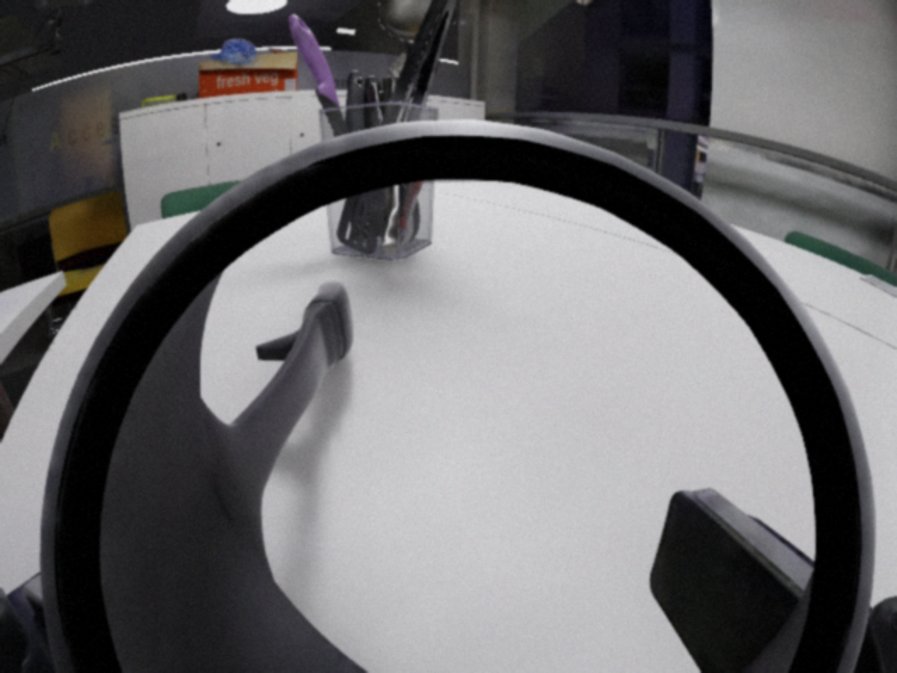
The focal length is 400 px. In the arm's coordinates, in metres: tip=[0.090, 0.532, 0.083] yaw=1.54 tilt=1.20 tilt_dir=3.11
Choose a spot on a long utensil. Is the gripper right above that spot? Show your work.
Long utensil: pixel (432, 24)
Going straight down, the gripper lands at: (434, 635)
Error right in the image ~ -0.019 m
Error up in the image ~ 0.357 m
Image right, in the arm's axes = (cos(yaw), sin(yaw)) = (cos(1.54), sin(1.54)) = (0.031, 1.000)
Image up, in the arm's axes = (-sin(yaw), cos(yaw)) = (-1.000, 0.031)
Move = error right * image right + error up * image up = -0.019 * (0.031, 1.000) + 0.357 * (-1.000, 0.031) = (-0.358, -0.008) m
Target = tip + move = (0.090, 0.532) + (-0.358, -0.008) = (-0.268, 0.524) m
Distance to move = sqrt((-0.358)**2 + (-0.008)**2) = 0.358 m
Lined up (within 0.02 m)? 0.358 >= 0.02, so no
